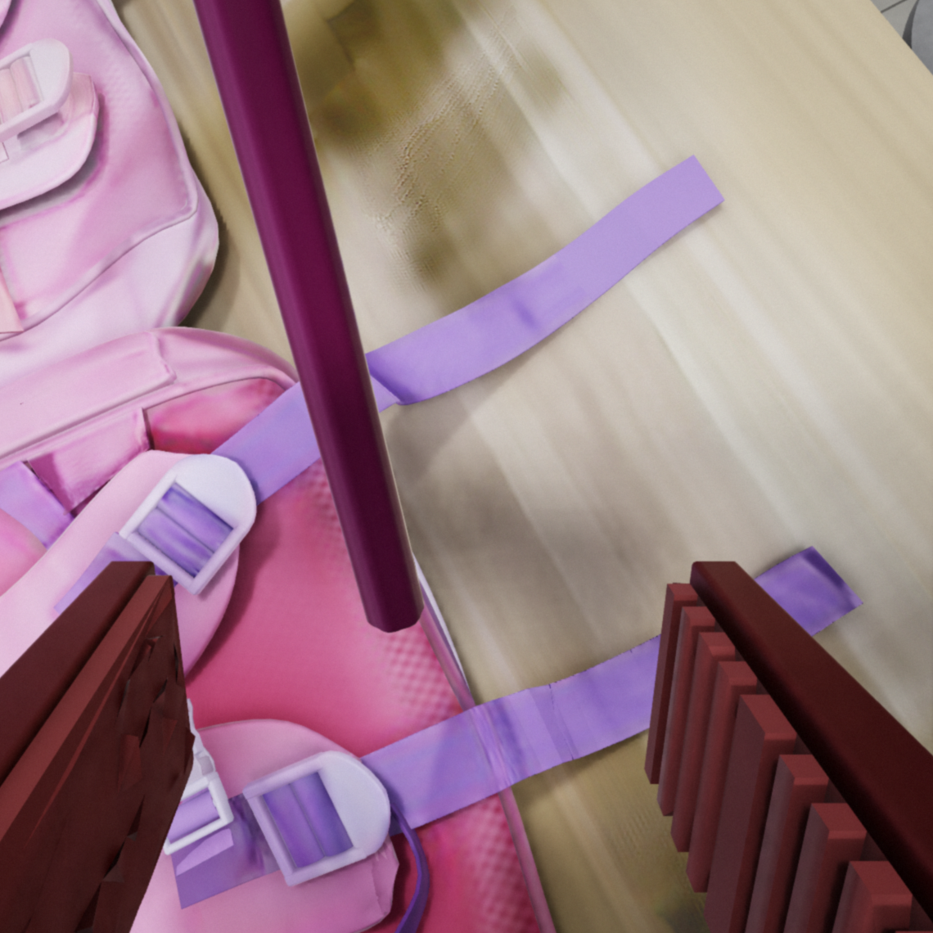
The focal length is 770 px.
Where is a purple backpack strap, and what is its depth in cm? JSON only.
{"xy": [425, 791], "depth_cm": 23.3}
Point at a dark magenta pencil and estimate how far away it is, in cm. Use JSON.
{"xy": [312, 252], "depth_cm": 8.3}
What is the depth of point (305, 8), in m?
0.370
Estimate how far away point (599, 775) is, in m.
0.272
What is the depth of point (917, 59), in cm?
33.0
